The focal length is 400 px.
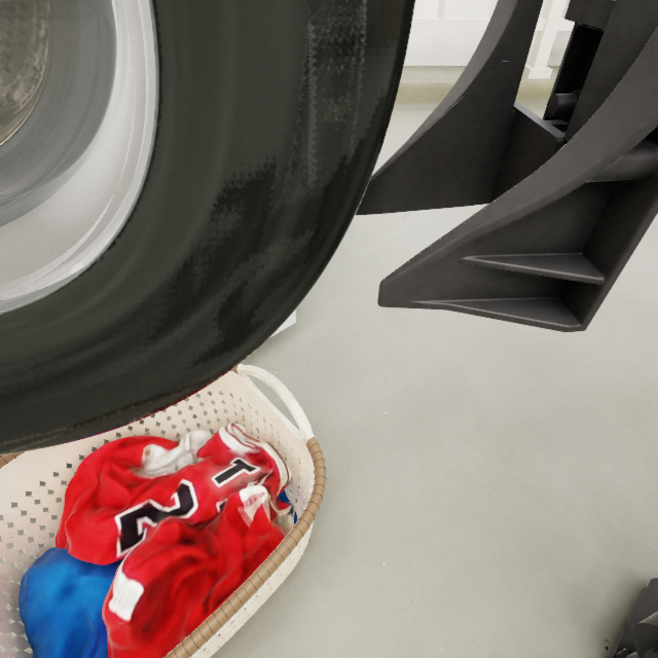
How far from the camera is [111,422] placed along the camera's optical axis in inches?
10.20

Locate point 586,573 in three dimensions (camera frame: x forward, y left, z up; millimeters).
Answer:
(413, -265, -251)

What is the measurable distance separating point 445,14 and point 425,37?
0.10m

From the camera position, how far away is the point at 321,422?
1.789ft

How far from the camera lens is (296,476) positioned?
0.42m

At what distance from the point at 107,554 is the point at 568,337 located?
26.84 inches

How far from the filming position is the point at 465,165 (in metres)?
0.21

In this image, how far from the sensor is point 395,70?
15.3cm

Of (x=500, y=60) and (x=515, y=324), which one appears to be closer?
(x=500, y=60)

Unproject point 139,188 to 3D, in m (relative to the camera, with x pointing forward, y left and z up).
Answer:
(0.189, 0.089, 0.066)

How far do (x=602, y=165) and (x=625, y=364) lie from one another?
0.63m

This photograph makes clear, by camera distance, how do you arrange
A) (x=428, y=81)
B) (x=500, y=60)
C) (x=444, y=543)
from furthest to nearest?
(x=428, y=81), (x=444, y=543), (x=500, y=60)

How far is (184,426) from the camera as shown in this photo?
471 mm

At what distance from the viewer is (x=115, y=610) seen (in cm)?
28.4

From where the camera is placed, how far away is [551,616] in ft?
1.27

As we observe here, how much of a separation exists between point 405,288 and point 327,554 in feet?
1.22

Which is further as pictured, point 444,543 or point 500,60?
point 444,543

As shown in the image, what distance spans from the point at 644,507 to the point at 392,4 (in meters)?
0.56

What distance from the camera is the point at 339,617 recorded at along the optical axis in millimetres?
388

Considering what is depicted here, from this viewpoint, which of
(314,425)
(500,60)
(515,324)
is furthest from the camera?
(515,324)

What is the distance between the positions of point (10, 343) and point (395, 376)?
0.47 meters

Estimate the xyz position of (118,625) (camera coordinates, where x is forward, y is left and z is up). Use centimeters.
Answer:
(28.6, 15.0, -21.1)
